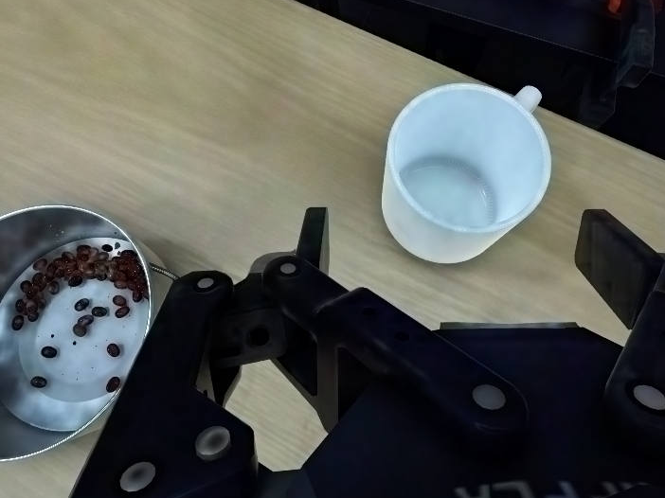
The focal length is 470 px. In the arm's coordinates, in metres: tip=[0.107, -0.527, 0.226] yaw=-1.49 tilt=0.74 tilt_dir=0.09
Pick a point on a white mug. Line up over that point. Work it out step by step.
White mug: at (486, 168)
Going straight down, the gripper lands at: (409, 276)
Offset right in the picture ≈ 0.048 m
Offset up in the picture ≈ 0.064 m
Picture right, in the arm's axes = (cos(yaw), sin(yaw)) = (cos(-1.49), sin(-1.49)) = (0.081, -0.997)
Picture up, in the arm's axes = (-sin(yaw), cos(yaw)) = (0.997, 0.081)
Move = offset right · picture right + offset up · picture up = 0.048 · (0.081, -0.997) + 0.064 · (0.997, 0.081) = (0.068, -0.043) m
Target = tip + move = (0.107, -0.527) + (0.068, -0.043) = (0.175, -0.570) m
Length of the move = √(0.068² + (-0.043)²) = 0.080 m
Lined up before moving (within 0.02 m)? 0.080 ≥ 0.02, so no
